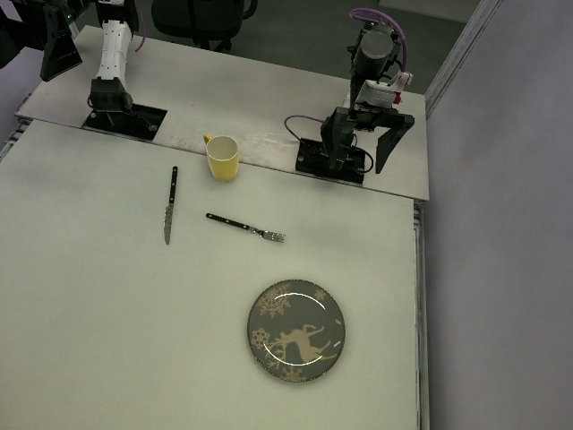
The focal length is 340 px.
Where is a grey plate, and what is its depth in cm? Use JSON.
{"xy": [288, 326], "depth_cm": 74.8}
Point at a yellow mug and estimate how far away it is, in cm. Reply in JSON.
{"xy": [224, 156], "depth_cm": 93.2}
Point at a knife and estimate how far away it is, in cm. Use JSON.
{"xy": [170, 213], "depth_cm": 85.3}
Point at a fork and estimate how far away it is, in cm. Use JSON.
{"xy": [266, 235], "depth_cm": 85.3}
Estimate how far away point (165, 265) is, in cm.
79.1
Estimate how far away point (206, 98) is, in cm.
105.3
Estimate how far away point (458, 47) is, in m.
0.983
